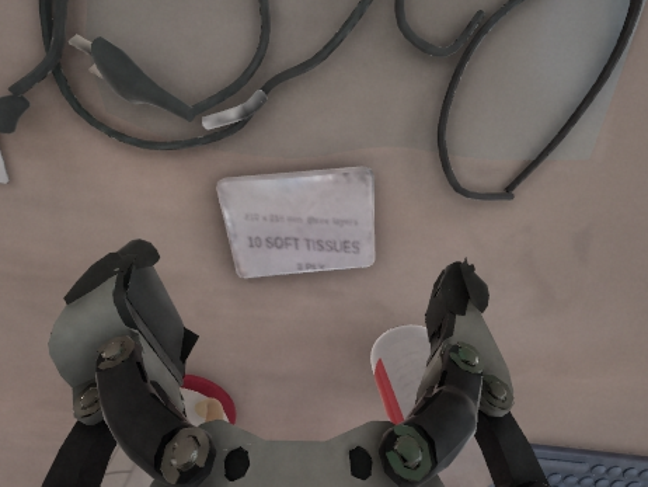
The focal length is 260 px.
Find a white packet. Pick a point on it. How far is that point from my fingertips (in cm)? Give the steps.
Where the fingertips would meet: pixel (303, 254), depth ≈ 13.0 cm
White packet: pixel (293, 239), depth ≈ 16.2 cm
Ahead = object depth − fingertip depth = 16.2 − 13.0 = 3.2 cm
Right of the fingertips ≈ -0.7 cm
Down from the fingertips ≈ -0.7 cm
Total distance = √(ahead² + right² + down²) = √(3.2² + (-0.7)² + (-0.7)²) = 3.3 cm
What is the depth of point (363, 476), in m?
0.054
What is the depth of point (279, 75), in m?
0.137
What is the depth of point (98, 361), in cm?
6.7
